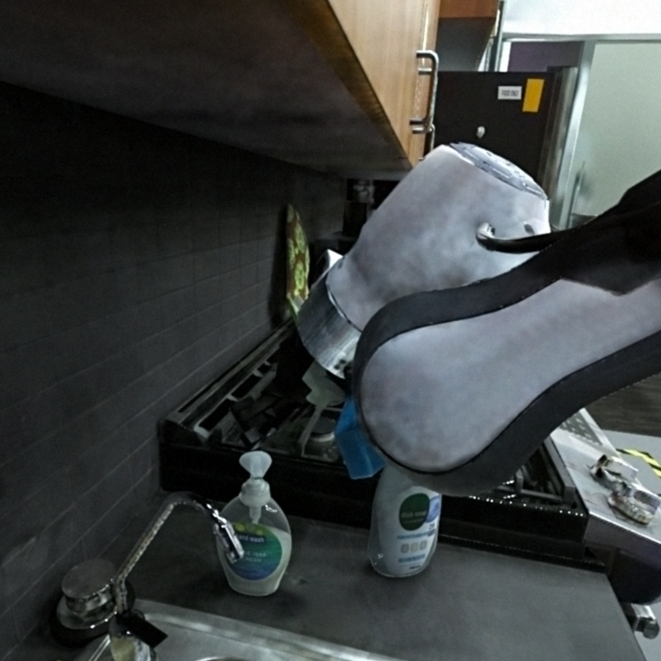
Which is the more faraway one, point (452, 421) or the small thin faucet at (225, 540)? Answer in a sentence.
Given point (452, 421) and the small thin faucet at (225, 540), the farther one from the lens is the small thin faucet at (225, 540).

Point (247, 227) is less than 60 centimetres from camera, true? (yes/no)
No

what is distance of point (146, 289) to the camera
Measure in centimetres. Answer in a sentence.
Point (146, 289) sits 60.3 centimetres from the camera.

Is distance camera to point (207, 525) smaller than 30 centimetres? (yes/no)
No

